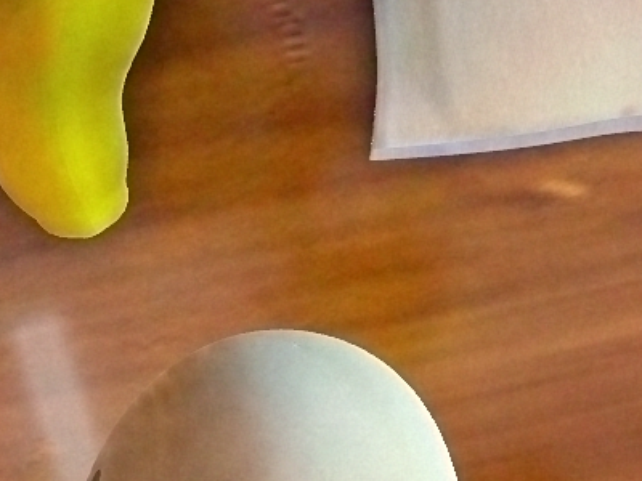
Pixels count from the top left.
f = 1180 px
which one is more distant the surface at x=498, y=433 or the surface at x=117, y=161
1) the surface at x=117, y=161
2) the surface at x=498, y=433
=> 2
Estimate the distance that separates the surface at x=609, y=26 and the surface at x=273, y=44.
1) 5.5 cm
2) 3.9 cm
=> 1
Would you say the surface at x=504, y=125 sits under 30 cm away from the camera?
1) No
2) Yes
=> 2
